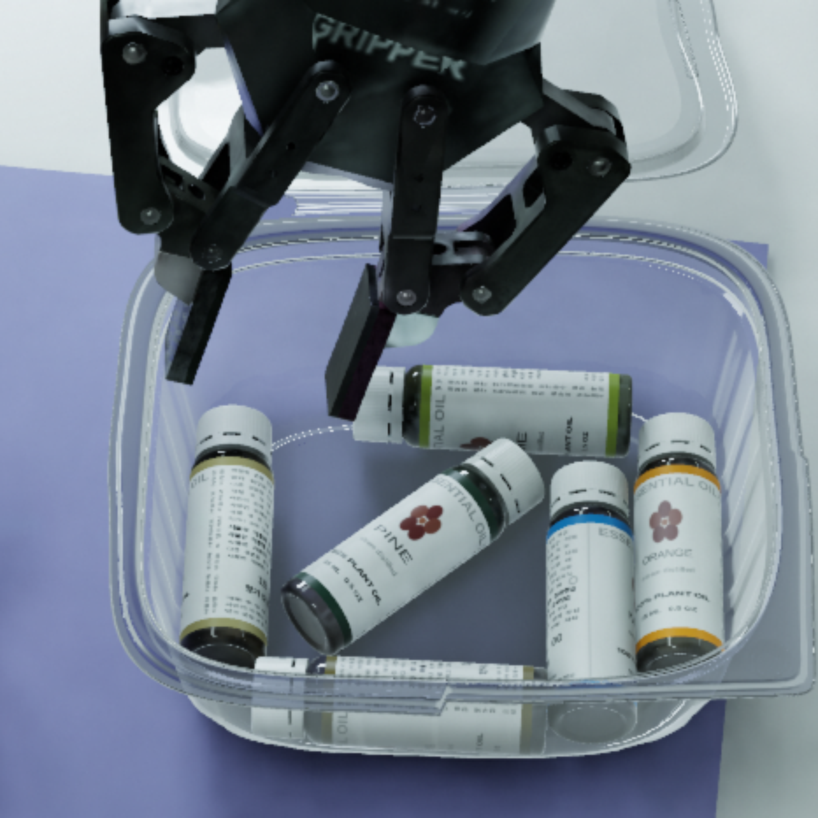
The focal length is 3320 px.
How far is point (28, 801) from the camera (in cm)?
89.0
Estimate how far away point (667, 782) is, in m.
0.887
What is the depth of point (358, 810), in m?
0.885
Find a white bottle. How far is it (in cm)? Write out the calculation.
Position in the image: (227, 611)
Edge pixels: (184, 554), (270, 559)
Size in pixels = √((270 − 184)² + (559 − 554)²) = 86 px
Physical size ≈ 2.4 cm
Depth = focal length × physical size ÷ size in pixels = 3320 × 2.4 ÷ 86 = 92.7 cm
